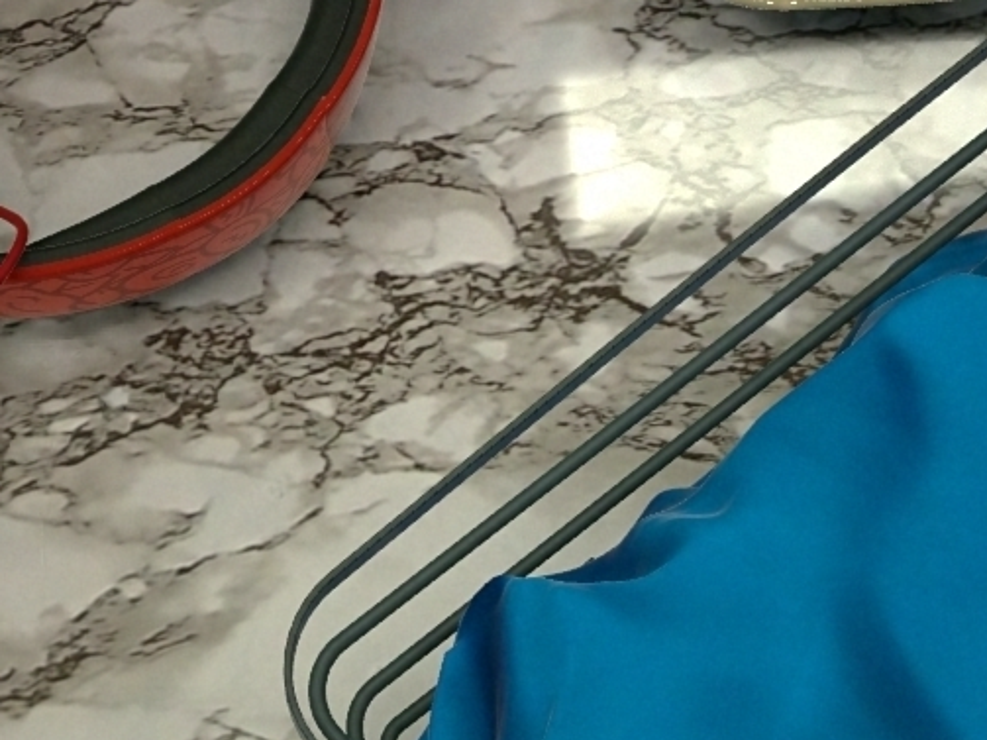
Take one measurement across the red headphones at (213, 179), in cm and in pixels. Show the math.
Real size ≈ 9.7 cm
Opposite edges: (55, 316), (376, 39)
Apparent size = sqrt((376 - 55)^2 + (316 - 39)^2) = 424 px
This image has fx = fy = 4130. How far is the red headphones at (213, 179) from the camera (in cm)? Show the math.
Distance from the camera = focal length * real size / apparent size = 4130 * 9.7 / 424 = 94.5 cm
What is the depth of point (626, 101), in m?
0.980
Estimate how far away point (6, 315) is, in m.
0.951
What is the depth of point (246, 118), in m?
0.942
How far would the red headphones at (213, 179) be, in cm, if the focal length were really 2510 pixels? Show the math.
Distance from the camera = focal length * real size / apparent size = 2510 * 9.7 / 424 = 57.4 cm
